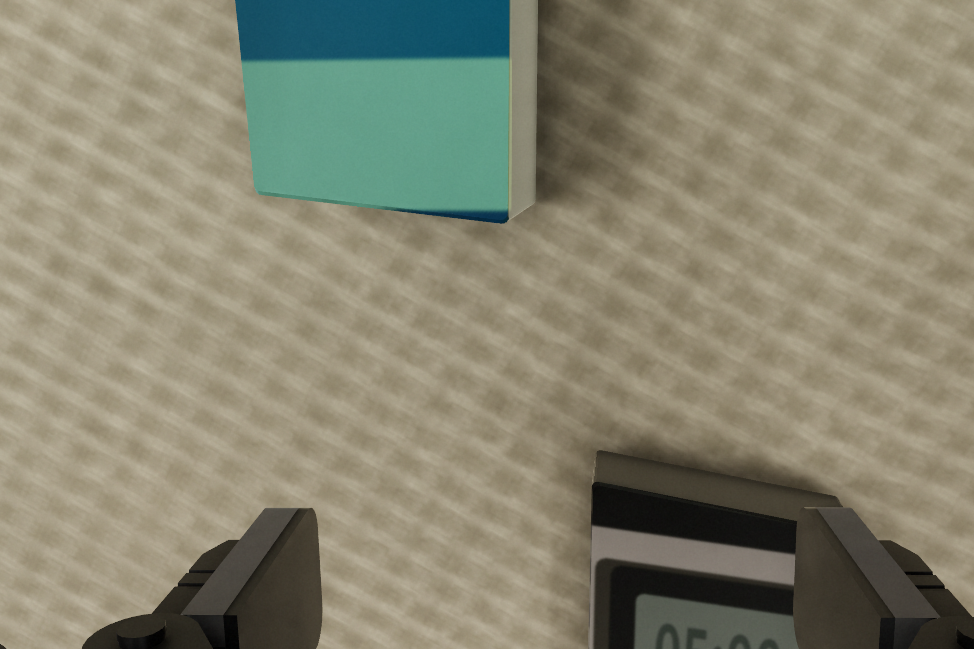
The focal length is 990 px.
<question>Tell me which way, left or right, the TCP should go for the surface at 390,251.
Options: left | right</question>
<answer>left</answer>
<question>How far is the surface at 50,355 in front of your fingers, counting only the direction they point?
Options: 4.0 cm | 8.3 cm | 17.4 cm</question>
<answer>8.3 cm</answer>
<question>How far forward until the jaws are level with the surface at 933,464?
Options: 6.8 cm | 2.5 cm | 4.2 cm | 1.6 cm</question>
<answer>6.8 cm</answer>
<question>Robot self-check: advance 11 cm in gripper direction; still short of the surface at 390,251?
Options: No | Yes</question>
<answer>No</answer>
